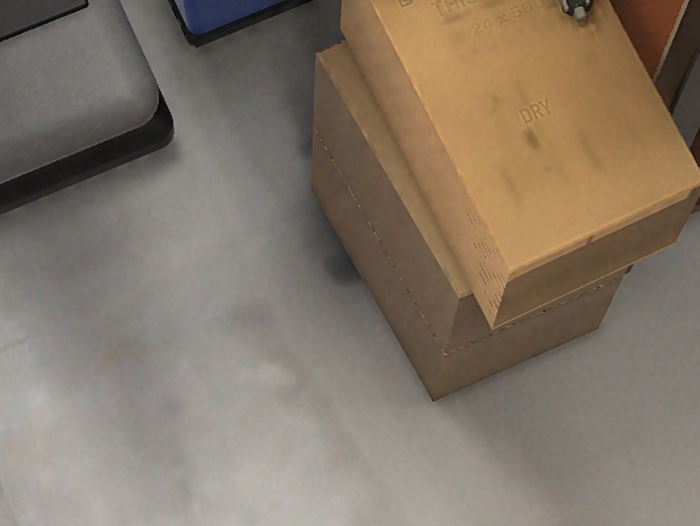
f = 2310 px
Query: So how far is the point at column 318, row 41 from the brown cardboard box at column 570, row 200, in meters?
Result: It's about 0.78 metres.
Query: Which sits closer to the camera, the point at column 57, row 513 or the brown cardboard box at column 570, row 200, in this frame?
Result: the brown cardboard box at column 570, row 200
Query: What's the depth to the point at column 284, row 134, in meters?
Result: Maybe 2.81 metres.
